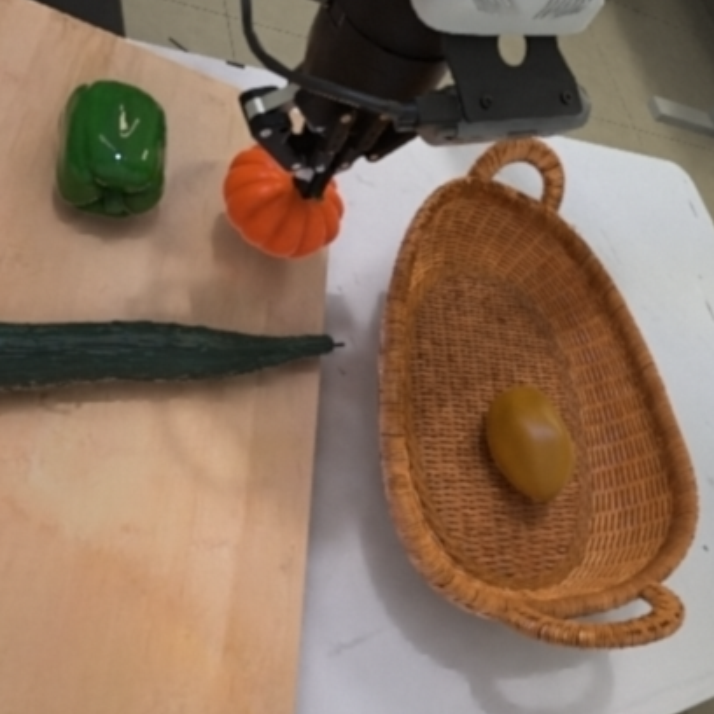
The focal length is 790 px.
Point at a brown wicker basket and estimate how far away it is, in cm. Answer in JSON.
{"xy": [497, 259], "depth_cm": 74.2}
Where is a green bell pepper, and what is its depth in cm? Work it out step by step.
Pixel: (132, 165)
Edge pixels: (107, 216), (117, 80)
Span in pixels = sqrt((117 - 107)^2 + (216 - 80)^2) = 136 px
Actual span: about 8.9 cm
Distance = focal length * actual span / span in pixels = 790 * 8.9 / 136 = 51.7 cm
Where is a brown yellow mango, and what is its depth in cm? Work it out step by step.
Pixel: (515, 438)
Edge pixels: (504, 392), (556, 496)
Span in pixels = sqrt((556 - 504)^2 + (496 - 392)^2) = 116 px
Actual span: about 9.0 cm
Distance = focal length * actual span / span in pixels = 790 * 9.0 / 116 = 61.3 cm
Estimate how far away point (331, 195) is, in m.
0.560
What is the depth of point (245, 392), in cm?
52.3
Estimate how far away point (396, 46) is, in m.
0.382
